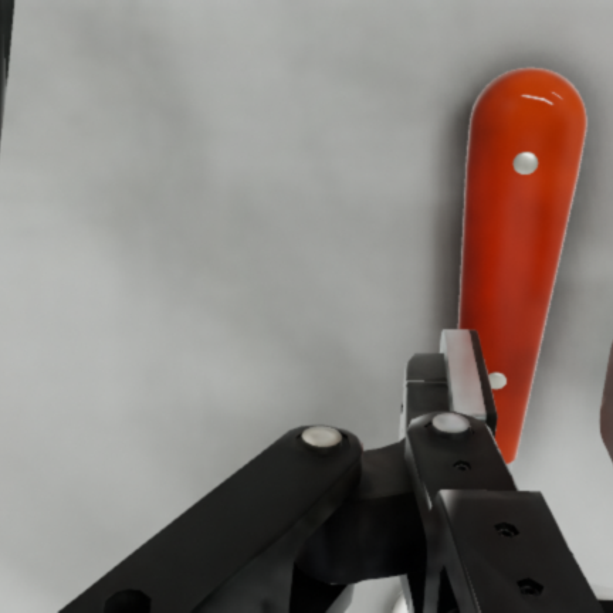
To aim the arm at the red handled utensil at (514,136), jog it seven millimetres to the left and forty-five millimetres up.
Depth-wise, along the approach, the red handled utensil lies in front of the fingers by eight millimetres.
Straight-line range from the fingertips to the spot at (480,304): twenty-one millimetres.
